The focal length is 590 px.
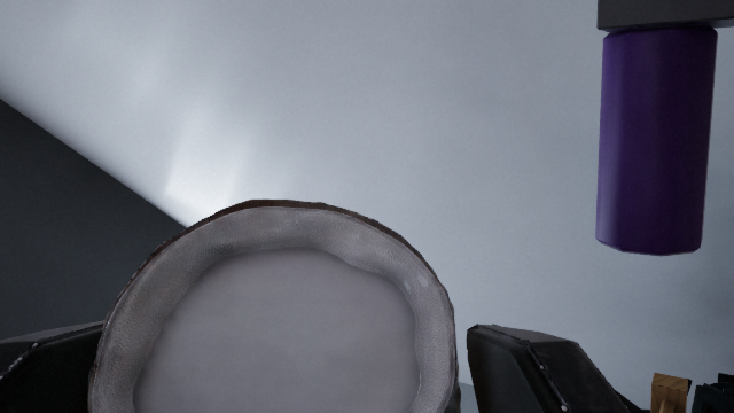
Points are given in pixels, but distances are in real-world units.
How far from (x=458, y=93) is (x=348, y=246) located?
1.063 meters

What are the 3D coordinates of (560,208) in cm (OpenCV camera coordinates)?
(45.5, 0.4, 139.5)

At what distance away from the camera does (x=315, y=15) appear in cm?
105.8

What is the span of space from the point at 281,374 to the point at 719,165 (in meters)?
1.181

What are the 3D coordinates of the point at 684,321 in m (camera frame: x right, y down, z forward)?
(0.945, 0.343, 1.766)

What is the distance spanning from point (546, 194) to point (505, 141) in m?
0.215

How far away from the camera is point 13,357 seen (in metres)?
0.071

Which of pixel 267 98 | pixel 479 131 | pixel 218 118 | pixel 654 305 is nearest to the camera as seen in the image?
pixel 479 131

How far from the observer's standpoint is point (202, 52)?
1.290m

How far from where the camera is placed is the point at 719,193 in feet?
3.749

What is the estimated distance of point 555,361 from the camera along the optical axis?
0.070 m

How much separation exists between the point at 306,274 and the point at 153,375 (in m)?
0.029

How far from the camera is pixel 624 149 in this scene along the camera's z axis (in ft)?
0.289

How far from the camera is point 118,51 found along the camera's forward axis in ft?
4.611

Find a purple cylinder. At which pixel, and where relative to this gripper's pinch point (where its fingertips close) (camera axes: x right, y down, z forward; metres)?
[635, 116], offset (0.052, -0.038, -0.019)

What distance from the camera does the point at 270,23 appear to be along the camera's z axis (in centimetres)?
112.2

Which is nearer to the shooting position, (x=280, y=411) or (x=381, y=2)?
(x=280, y=411)

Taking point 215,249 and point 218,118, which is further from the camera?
point 218,118
